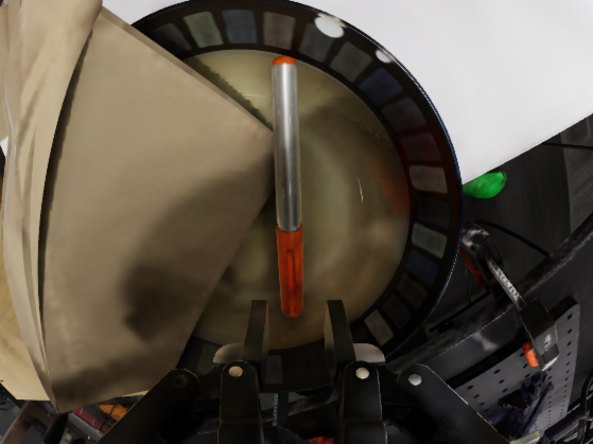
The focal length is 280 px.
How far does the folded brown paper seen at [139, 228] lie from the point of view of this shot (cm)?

8.7 centimetres

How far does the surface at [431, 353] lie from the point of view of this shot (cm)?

17.3 centimetres

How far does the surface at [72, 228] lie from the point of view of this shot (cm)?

6.7 centimetres

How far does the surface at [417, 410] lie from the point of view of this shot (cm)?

8.7 centimetres

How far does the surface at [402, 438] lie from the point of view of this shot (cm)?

20.9 centimetres

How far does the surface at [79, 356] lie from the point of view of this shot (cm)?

8.5 centimetres

